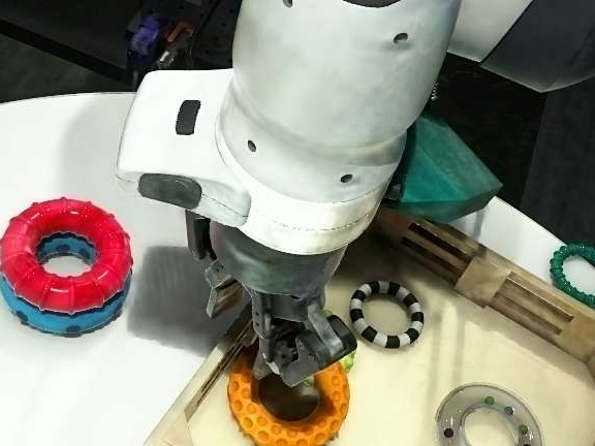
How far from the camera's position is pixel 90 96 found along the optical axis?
0.890 metres

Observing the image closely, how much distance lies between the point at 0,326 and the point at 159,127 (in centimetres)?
31.1

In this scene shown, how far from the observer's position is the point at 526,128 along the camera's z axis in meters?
1.150

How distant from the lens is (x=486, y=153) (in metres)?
1.112

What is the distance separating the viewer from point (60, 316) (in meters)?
0.727

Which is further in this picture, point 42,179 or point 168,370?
point 42,179

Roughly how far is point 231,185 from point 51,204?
31.3 centimetres

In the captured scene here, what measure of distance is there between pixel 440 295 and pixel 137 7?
1.647ft

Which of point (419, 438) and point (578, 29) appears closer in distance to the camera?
point (578, 29)

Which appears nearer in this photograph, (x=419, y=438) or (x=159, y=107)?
(x=159, y=107)

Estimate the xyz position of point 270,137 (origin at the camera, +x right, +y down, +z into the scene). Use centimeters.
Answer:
(-1.2, -3.6, 44.0)

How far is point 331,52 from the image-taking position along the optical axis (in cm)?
38.3

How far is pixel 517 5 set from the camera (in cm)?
45.2

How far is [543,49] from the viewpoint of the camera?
460mm

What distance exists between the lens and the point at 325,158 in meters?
0.439

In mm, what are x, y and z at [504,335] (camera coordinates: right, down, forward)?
(168, 91, 841)

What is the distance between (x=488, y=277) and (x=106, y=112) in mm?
350
